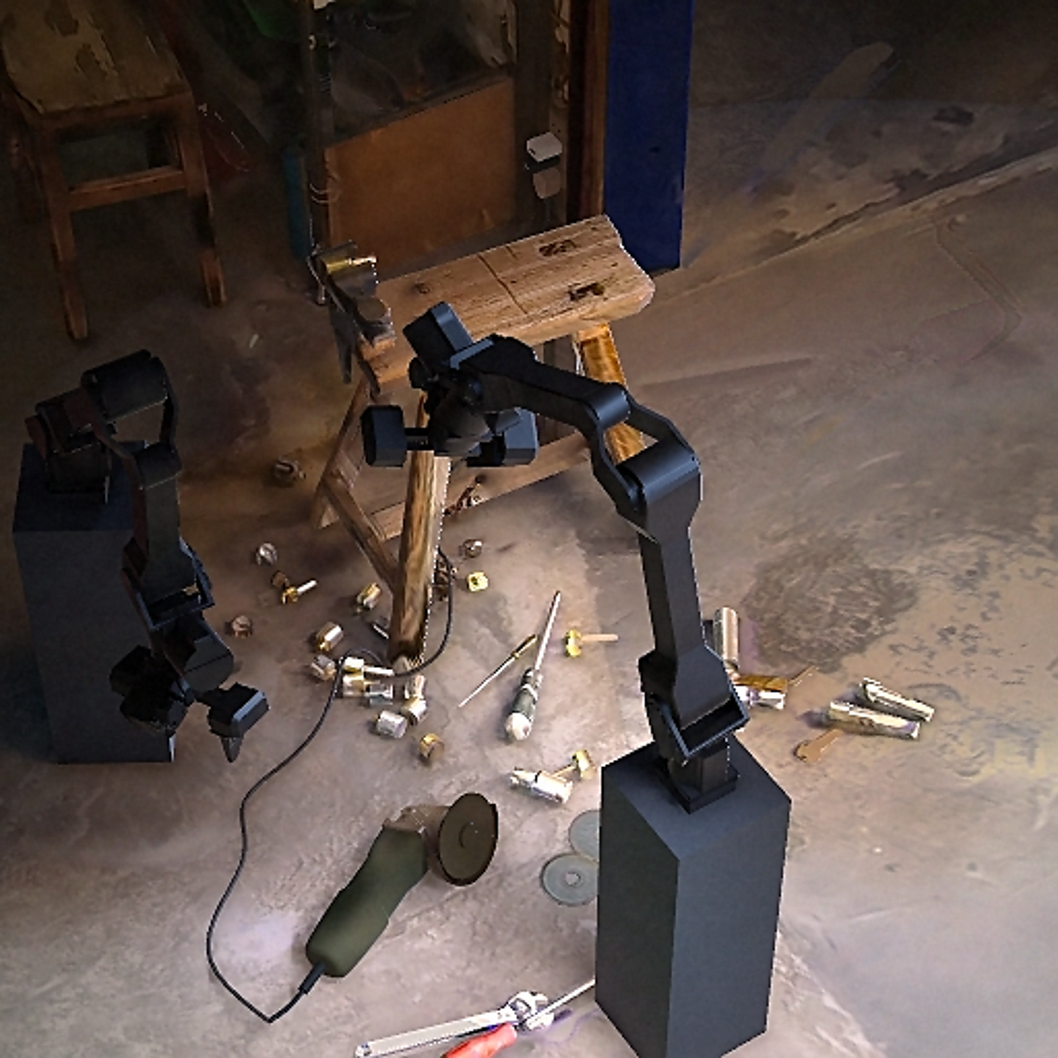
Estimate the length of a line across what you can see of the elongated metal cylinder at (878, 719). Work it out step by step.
True span: about 11.4 cm
Edge pixels: (829, 708), (917, 729)
Apparent span = sqrt((917 - 829)^2 + (729 - 708)^2) = 90 px
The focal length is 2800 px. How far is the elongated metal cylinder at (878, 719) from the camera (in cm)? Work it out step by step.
Distance = focal length * true span / apparent span = 2800 * 11.4 / 90 = 354.7 cm
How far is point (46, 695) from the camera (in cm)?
331.4
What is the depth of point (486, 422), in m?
2.836
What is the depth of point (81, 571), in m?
3.158
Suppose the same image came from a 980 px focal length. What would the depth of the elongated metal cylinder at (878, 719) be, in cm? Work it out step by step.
Distance = focal length * true span / apparent span = 980 * 11.4 / 90 = 124.1 cm
